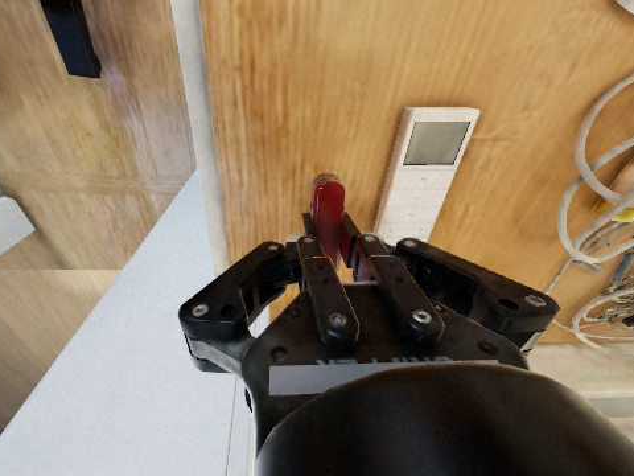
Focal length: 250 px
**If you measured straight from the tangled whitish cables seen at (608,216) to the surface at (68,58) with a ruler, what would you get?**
101.2 cm

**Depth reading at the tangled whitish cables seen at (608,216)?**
18.3 cm

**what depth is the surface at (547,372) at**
34.6 cm

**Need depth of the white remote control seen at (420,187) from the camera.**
18.7 cm

